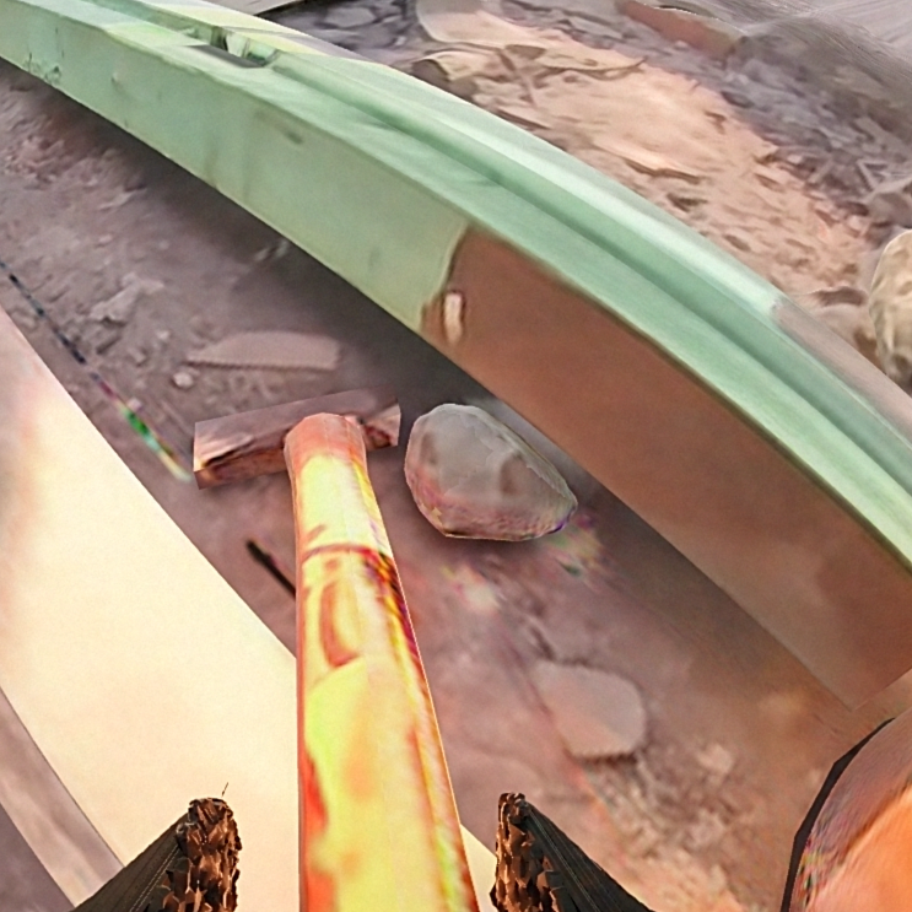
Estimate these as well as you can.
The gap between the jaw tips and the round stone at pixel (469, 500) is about 0.14 m.
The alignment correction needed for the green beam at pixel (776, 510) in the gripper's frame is 0.11 m right and 0.02 m up.
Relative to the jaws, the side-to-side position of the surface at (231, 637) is 0.03 m left.
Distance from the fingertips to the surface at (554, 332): 0.15 m.
